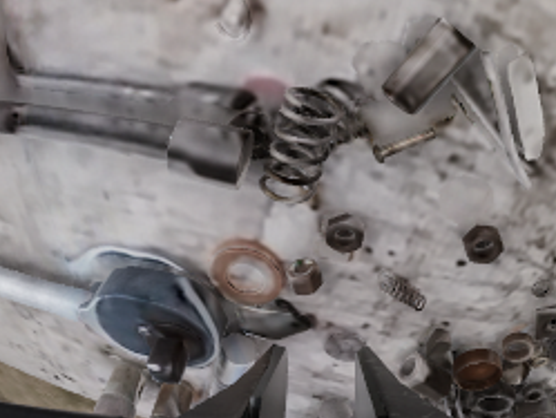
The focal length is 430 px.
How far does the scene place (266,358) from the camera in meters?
0.121

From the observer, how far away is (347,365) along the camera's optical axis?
0.200 meters

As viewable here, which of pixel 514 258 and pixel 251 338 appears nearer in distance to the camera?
pixel 514 258

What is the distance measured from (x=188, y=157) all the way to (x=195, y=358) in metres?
0.097

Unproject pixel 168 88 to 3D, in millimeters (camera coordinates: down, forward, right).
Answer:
(-41, 138, -37)

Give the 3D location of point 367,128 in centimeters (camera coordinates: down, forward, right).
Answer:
(-2.6, 13.4, 2.8)

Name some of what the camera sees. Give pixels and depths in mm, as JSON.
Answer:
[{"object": "dark nut", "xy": [353, 242], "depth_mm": 151}, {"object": "long socket wrench", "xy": [204, 153], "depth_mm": 124}, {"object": "coupling nut", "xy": [441, 59], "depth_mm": 105}, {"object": "copper washer", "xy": [246, 300], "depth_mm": 182}, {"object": "ratchet", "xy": [141, 311], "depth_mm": 170}]

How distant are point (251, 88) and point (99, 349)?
0.598 feet

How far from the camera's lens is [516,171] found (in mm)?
126

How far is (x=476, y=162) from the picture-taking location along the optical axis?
5.19 inches

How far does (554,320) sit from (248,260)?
13.9 cm

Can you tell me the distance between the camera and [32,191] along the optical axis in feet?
0.564

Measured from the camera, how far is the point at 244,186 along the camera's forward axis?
15.4cm

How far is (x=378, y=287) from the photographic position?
16.9 centimetres

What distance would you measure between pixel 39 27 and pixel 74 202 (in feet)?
0.244

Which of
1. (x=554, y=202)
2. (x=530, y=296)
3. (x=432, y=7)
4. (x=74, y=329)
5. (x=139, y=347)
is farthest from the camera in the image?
(x=74, y=329)

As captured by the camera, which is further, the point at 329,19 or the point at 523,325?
the point at 523,325

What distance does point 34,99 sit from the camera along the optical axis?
0.147 m
